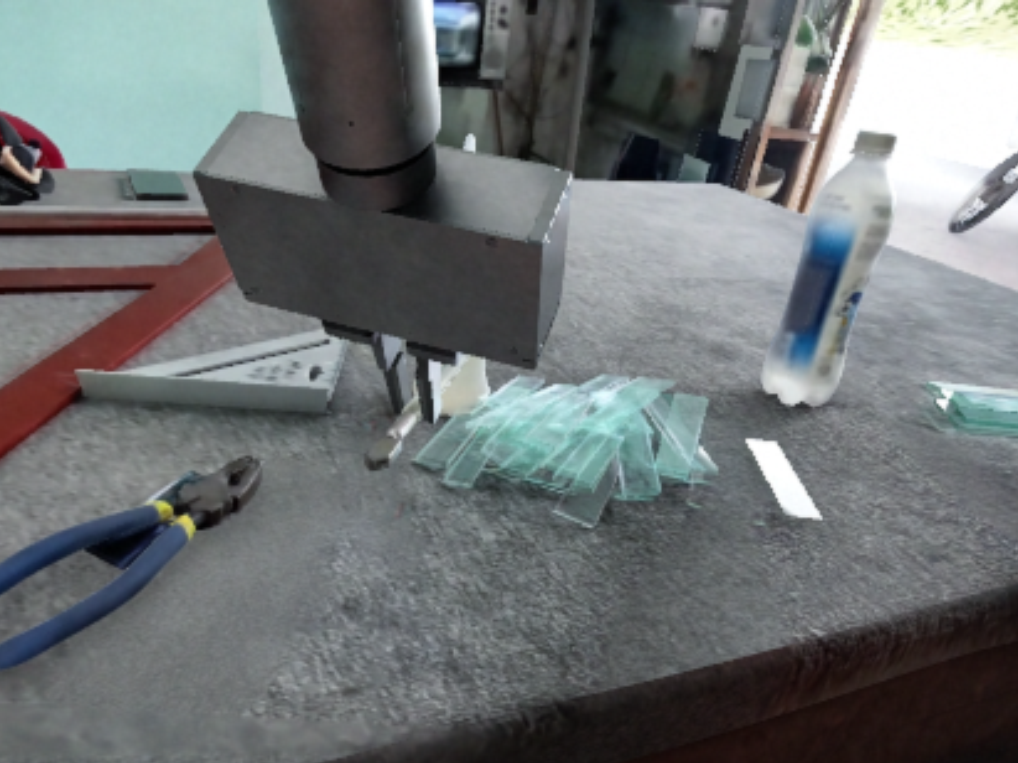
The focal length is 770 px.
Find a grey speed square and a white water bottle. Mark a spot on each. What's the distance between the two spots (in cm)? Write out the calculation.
Grey speed square: at (263, 385), depth ≈ 56.0 cm
White water bottle: at (821, 343), depth ≈ 62.6 cm
Difference across the image ≈ 43.6 cm
Depth difference = 62.6 - 56.0 = 6.6 cm
Distance = sqrt(difference across the image^2 + depth difference^2) = sqrt(43.6^2 + 6.6^2) = 44.1 cm
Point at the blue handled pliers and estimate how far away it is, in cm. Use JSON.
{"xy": [224, 484], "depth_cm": 45.0}
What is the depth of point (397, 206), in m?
0.292
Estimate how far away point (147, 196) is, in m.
1.047
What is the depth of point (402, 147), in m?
0.269
